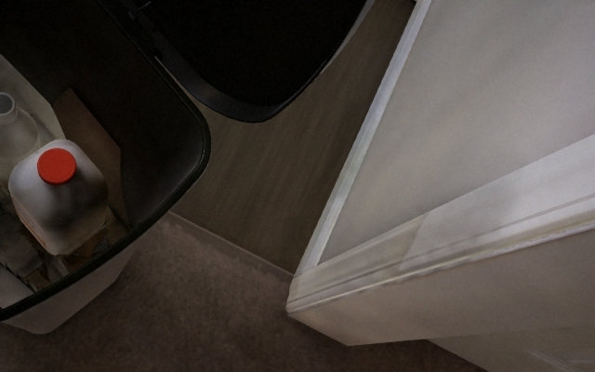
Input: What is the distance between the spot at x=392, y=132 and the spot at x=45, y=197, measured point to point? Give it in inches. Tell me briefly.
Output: Around 20.2 inches.
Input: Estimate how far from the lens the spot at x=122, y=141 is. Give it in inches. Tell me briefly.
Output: Depth: 28.8 inches.
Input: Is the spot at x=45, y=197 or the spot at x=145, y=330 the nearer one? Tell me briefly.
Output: Closer: the spot at x=45, y=197
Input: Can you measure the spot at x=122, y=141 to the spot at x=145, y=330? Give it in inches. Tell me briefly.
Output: That's roughly 17.1 inches.
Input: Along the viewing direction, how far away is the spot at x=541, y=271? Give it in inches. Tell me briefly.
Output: Close to 20.2 inches.
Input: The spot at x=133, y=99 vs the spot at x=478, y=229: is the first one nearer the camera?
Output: no
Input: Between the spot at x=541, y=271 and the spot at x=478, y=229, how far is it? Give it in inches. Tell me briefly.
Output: Straight line: 2.4 inches.
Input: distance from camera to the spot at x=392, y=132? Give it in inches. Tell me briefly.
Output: Maybe 40.8 inches.
